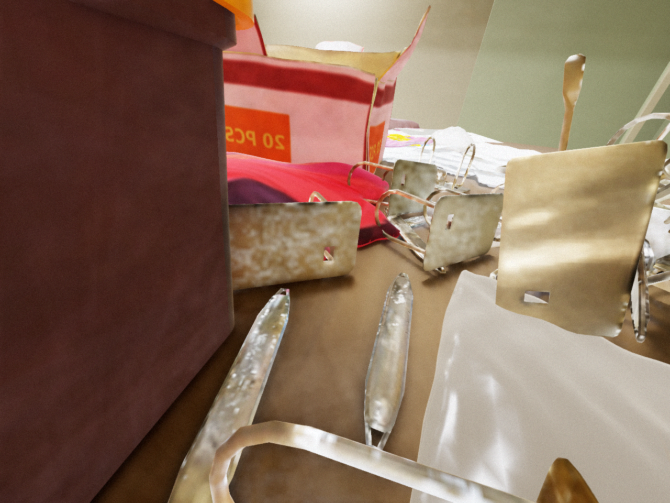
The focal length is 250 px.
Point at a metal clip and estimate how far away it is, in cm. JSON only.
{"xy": [590, 260], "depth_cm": 12.2}
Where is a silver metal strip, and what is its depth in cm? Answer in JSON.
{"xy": [380, 384], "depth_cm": 10.9}
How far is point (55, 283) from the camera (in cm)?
4.9
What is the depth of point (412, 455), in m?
0.09
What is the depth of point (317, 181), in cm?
27.0
